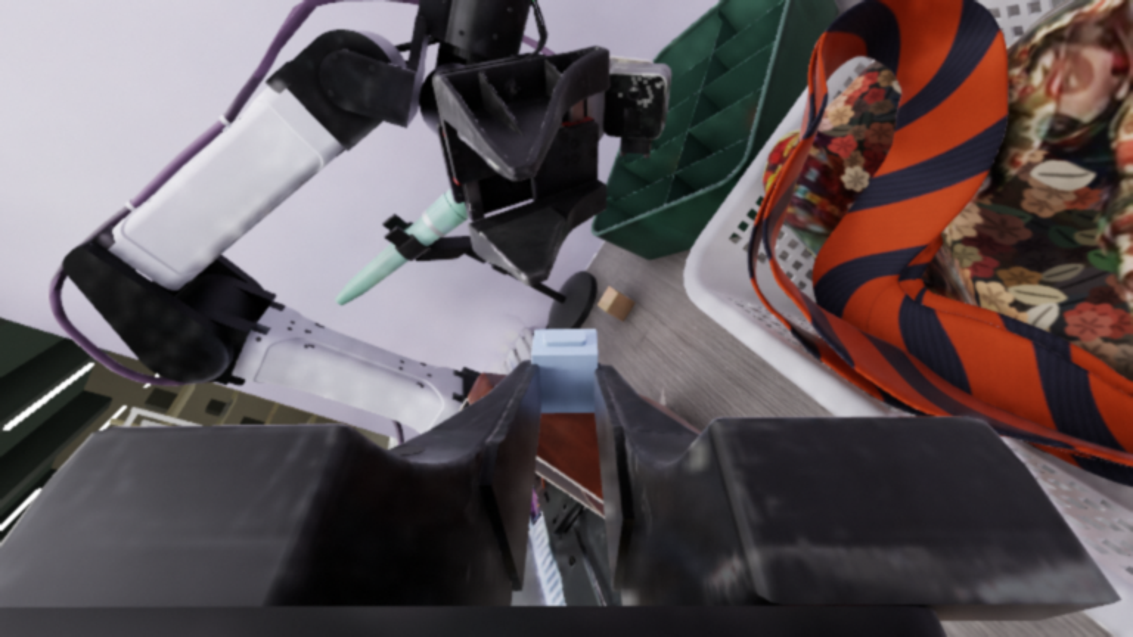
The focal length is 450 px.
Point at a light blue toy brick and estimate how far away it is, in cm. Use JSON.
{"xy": [577, 354], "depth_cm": 13.6}
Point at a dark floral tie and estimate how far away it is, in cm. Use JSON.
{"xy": [1058, 216], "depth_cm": 20.8}
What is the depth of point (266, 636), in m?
0.025
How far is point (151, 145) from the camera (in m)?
0.585
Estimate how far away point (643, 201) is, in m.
0.565
